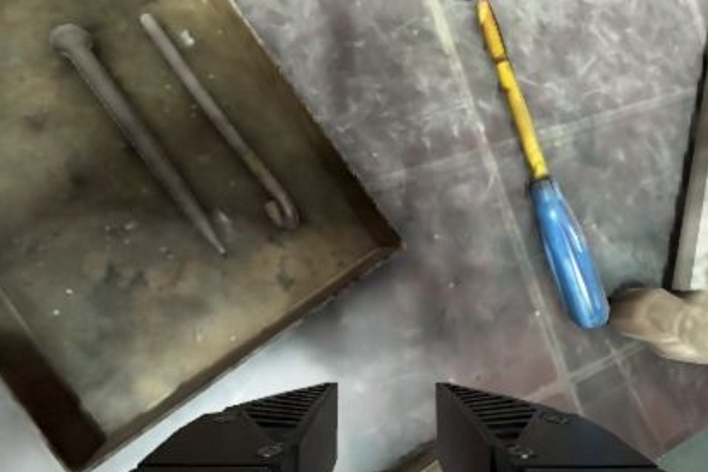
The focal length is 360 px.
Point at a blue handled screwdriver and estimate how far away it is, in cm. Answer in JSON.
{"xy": [566, 234], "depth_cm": 21.1}
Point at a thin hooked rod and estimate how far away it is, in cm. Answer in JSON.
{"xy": [196, 90], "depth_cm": 17.7}
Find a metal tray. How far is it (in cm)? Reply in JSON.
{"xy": [31, 282], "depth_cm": 16.1}
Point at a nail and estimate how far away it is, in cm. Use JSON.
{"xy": [69, 38], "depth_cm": 16.0}
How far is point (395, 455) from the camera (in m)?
0.199
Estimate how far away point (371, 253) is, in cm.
19.8
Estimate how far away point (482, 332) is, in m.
0.217
